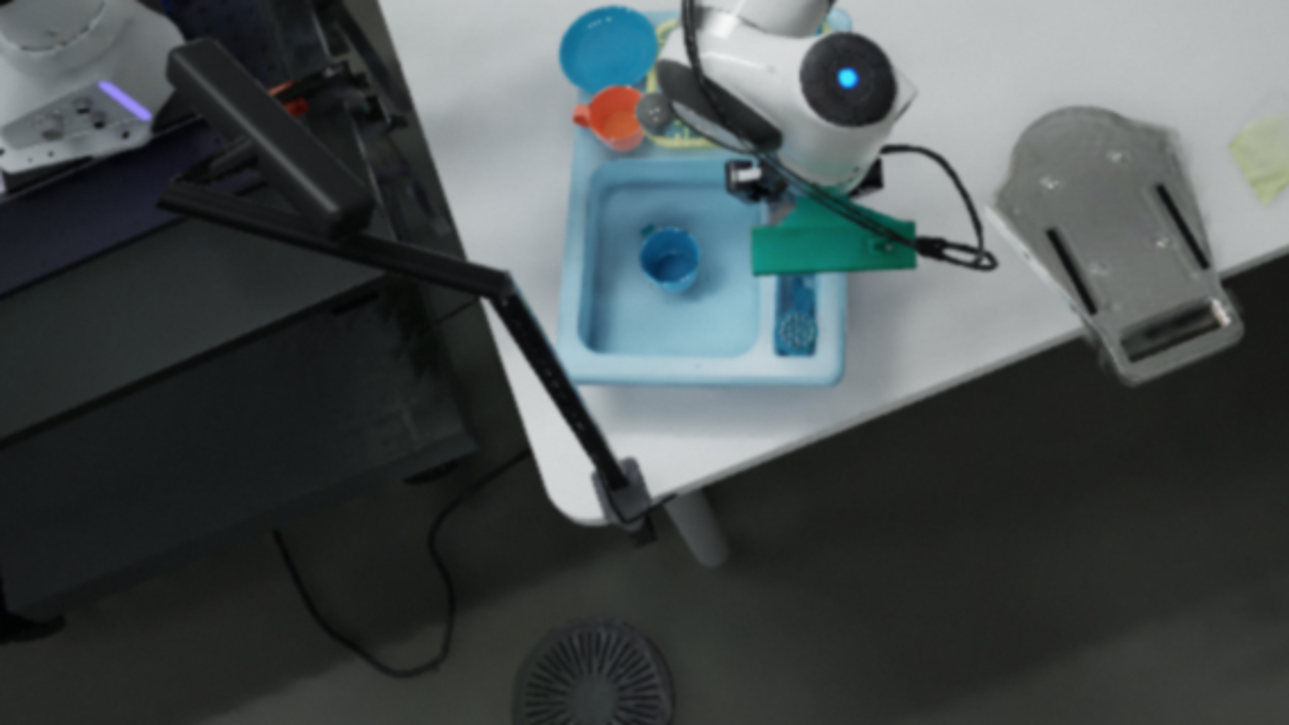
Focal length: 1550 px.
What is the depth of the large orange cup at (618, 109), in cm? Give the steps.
Actual span ≈ 5.9 cm
Edges: (599, 137), (633, 88)
Span in the image = √((633 − 599)² + (137 − 88)²) = 60 px
Depth = focal length × actual span ÷ span in the image = 1550 × 5.9 ÷ 60 = 152.4 cm
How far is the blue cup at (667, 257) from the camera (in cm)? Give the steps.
Actual span ≈ 6.1 cm
Edges: (638, 257), (700, 257)
Span in the image = 700 − 638 = 62 px
Depth = focal length × actual span ÷ span in the image = 1550 × 6.1 ÷ 62 = 152.5 cm
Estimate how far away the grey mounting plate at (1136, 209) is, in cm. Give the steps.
Actual span ≈ 28.5 cm
Edges: (1055, 109), (1163, 373)
Span in the image = √((1163 − 1055)² + (373 − 109)²) = 285 px
Depth = focal length × actual span ÷ span in the image = 1550 × 28.5 ÷ 285 = 155.0 cm
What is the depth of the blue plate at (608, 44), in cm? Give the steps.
Actual span ≈ 10.0 cm
Edges: (559, 60), (656, 36)
Span in the image = √((656 − 559)² + (60 − 36)²) = 100 px
Depth = focal length × actual span ÷ span in the image = 1550 × 10.0 ÷ 100 = 155.0 cm
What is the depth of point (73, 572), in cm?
204.0
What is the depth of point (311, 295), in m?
1.494
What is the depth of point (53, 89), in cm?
148.1
